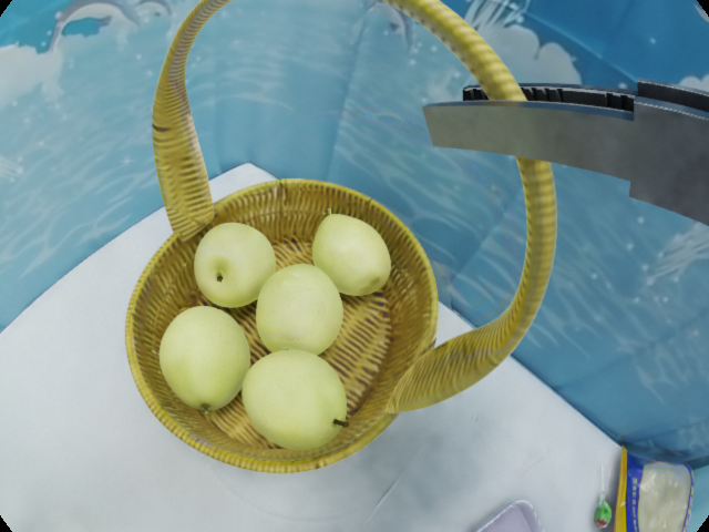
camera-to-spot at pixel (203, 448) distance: 13.8 cm
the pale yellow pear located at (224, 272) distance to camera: 22.7 cm
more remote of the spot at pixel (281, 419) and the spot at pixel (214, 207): The spot at pixel (214, 207)
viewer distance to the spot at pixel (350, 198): 30.8 cm
